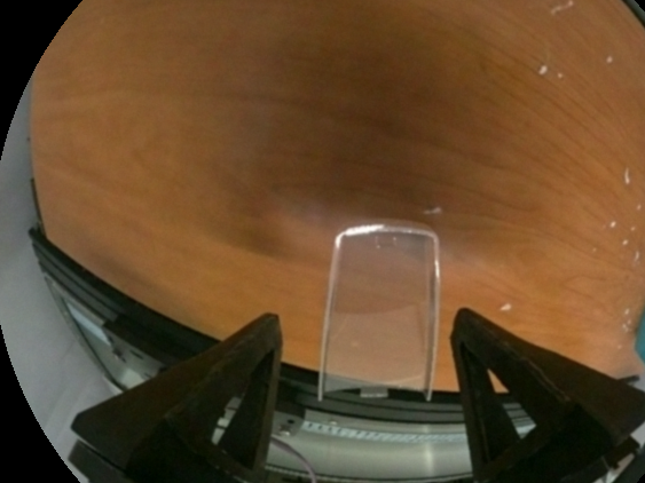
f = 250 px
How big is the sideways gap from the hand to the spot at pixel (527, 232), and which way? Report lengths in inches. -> right 3 in
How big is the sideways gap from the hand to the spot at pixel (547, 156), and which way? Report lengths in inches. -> right 3 in
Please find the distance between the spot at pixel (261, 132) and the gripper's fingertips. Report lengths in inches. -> 4 in
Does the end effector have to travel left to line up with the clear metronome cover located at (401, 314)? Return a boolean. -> false
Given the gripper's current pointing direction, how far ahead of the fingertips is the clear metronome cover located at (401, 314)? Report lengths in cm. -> 3 cm
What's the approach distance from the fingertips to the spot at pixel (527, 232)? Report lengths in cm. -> 3 cm
